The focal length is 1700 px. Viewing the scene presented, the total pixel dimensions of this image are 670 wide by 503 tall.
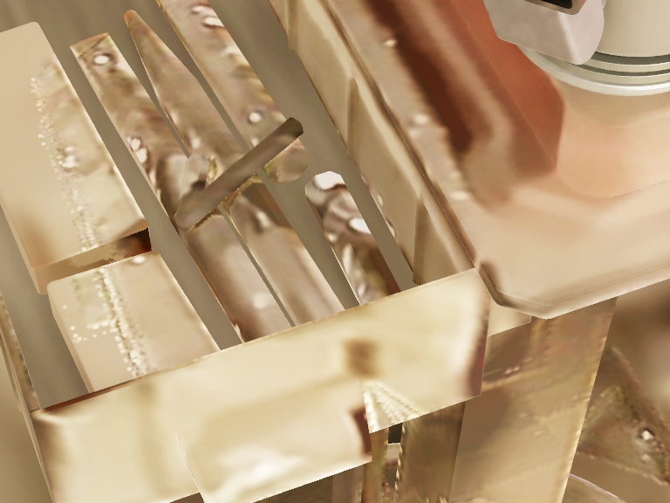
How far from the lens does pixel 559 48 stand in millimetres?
424

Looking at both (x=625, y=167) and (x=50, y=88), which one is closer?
(x=625, y=167)

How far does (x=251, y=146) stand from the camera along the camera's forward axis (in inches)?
23.36

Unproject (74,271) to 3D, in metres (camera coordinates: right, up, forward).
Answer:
(-0.086, -0.006, 0.561)

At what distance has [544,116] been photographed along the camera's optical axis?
497mm

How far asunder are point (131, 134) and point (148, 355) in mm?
97

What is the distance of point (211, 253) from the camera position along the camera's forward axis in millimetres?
556

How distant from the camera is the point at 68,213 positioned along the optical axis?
566 mm

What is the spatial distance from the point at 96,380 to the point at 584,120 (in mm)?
170

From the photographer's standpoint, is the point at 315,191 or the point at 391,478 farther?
the point at 391,478

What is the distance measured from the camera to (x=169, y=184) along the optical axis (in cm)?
57.4

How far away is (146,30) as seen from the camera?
24.56 inches

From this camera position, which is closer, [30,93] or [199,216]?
[199,216]

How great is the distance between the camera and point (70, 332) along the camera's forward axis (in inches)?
21.07

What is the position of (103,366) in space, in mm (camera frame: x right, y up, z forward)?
(-72, -36, 527)

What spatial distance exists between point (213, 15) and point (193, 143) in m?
0.062

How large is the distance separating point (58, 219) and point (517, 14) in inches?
8.06

